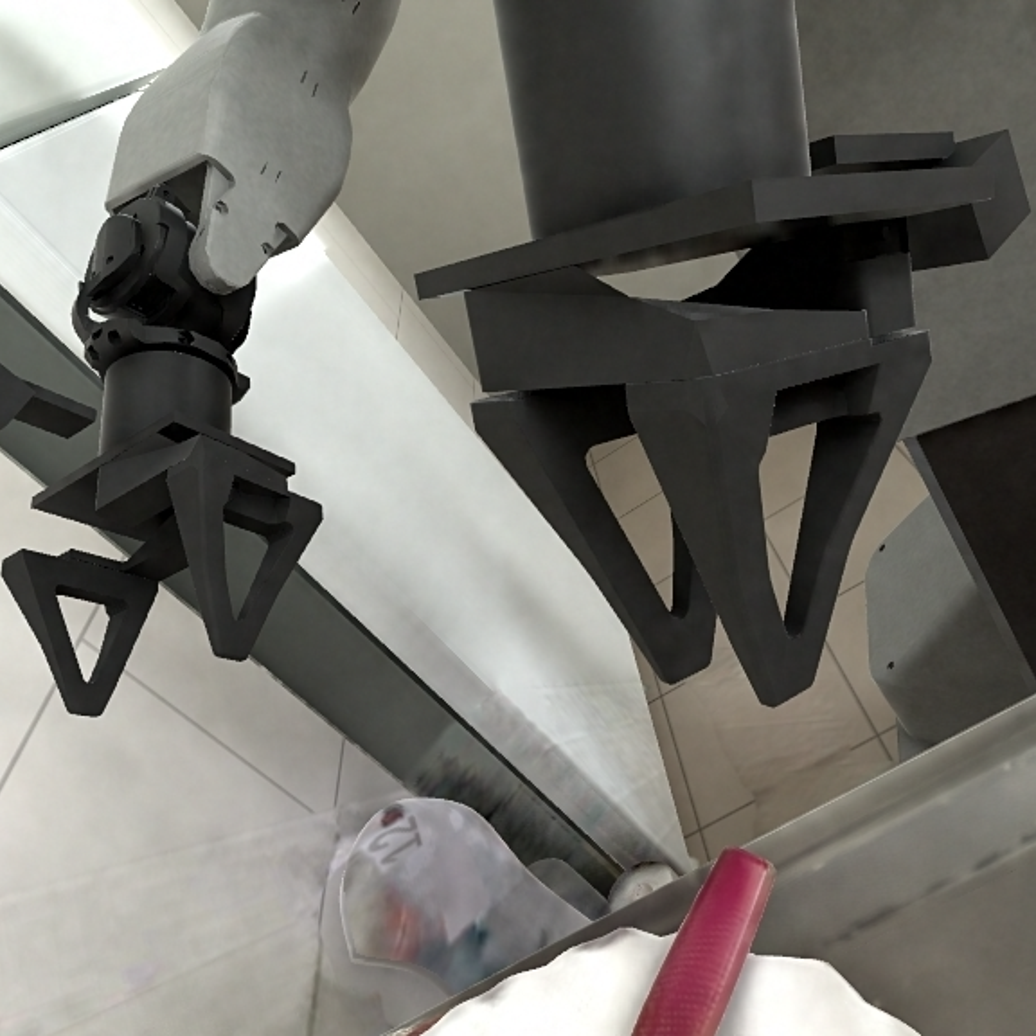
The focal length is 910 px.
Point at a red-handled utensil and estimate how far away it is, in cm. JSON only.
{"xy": [709, 925], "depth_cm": 22.1}
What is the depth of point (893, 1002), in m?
0.23
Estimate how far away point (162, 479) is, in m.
0.38
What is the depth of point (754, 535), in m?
0.17
